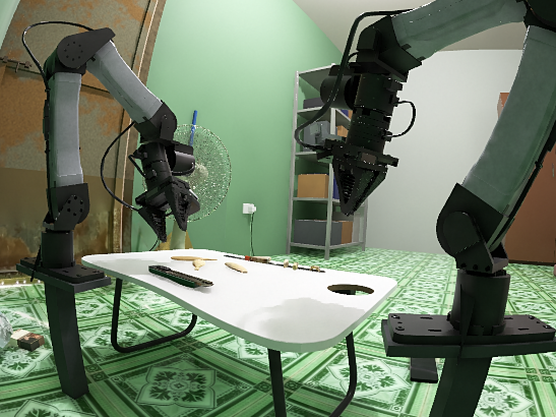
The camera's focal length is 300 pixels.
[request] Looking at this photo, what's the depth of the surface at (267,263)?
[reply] 682 mm
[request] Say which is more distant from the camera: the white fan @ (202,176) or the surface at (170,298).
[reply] the white fan @ (202,176)
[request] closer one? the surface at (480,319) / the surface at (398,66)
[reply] the surface at (480,319)
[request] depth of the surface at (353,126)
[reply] 396 mm
